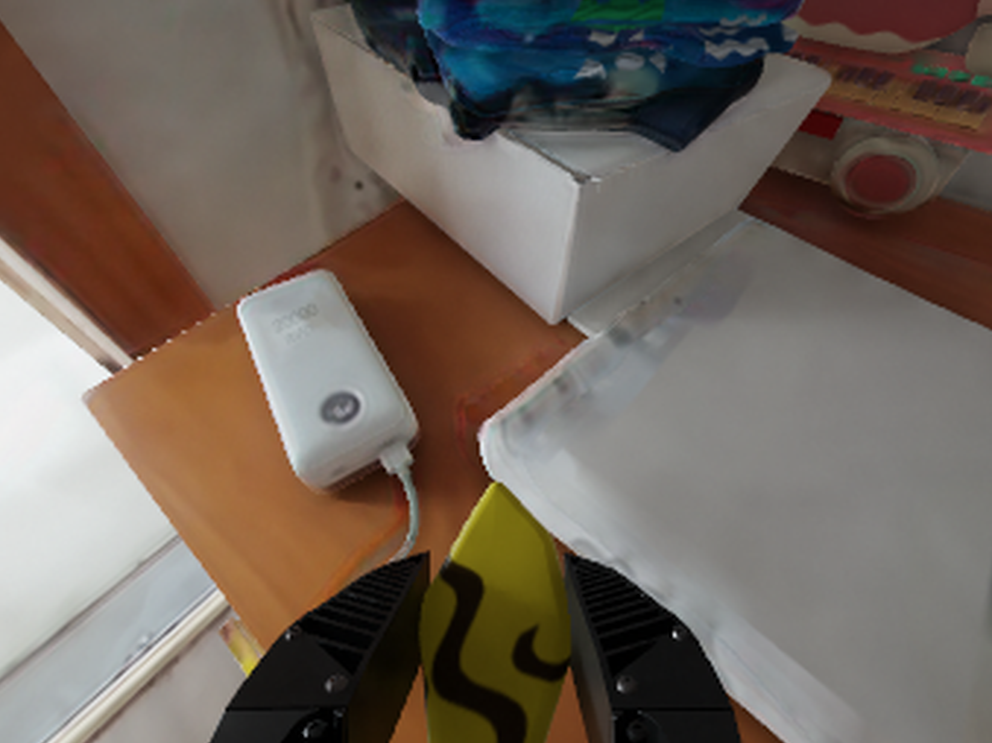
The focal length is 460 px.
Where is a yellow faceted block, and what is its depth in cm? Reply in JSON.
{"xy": [490, 697], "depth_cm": 11.9}
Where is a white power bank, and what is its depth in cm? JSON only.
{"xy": [305, 323], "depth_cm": 30.2}
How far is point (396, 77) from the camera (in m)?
0.335
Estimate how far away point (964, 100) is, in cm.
34.4
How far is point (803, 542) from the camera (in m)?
0.222
